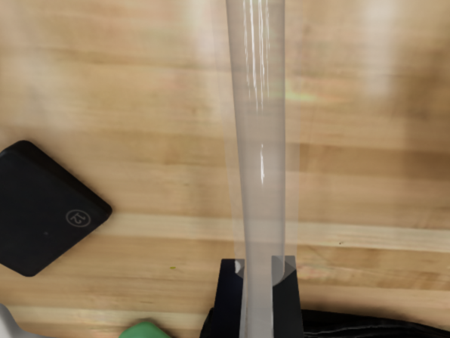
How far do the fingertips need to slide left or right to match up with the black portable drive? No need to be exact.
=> Left by 8 inches.
